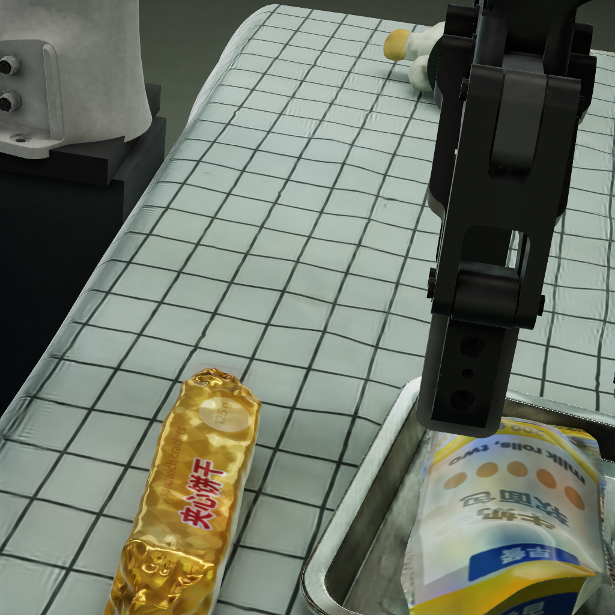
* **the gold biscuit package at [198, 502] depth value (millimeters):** 699
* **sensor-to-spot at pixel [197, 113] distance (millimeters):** 1271
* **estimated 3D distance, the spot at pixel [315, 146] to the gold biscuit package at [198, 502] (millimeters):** 574
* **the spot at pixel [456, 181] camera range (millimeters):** 323
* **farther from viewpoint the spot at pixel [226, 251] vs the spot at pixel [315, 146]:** spot at pixel [315, 146]
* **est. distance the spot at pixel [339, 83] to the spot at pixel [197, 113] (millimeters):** 164
